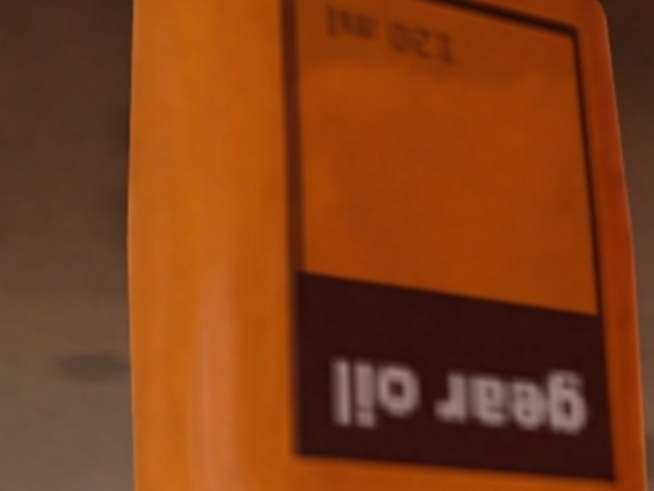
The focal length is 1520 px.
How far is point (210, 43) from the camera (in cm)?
15.9
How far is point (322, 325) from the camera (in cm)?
15.2
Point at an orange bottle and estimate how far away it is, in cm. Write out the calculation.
Location: (391, 437)
Edge pixels: (135, 489), (645, 474)
Apparent span = √((645 − 135)² + (489 − 474)²) = 510 px
Physical span ≈ 5.5 cm
Depth = focal length × physical span ÷ apparent span = 1520 × 5.5 ÷ 510 = 16.4 cm
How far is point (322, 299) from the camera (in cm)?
15.3
